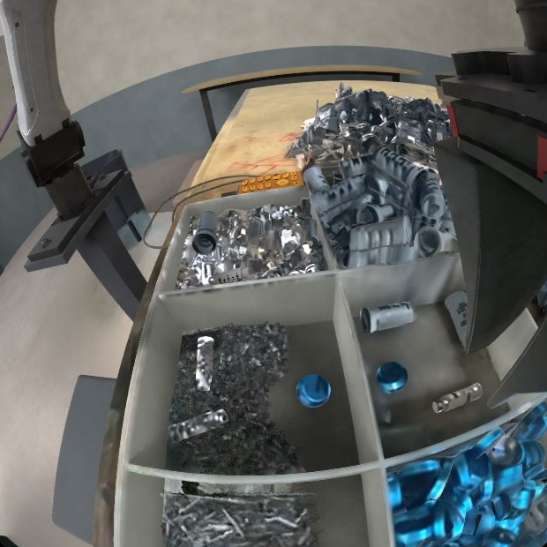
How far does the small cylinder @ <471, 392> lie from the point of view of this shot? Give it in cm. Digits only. 9.5
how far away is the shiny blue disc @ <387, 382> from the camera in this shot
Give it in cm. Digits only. 11.2
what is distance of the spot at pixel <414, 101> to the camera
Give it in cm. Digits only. 27.7
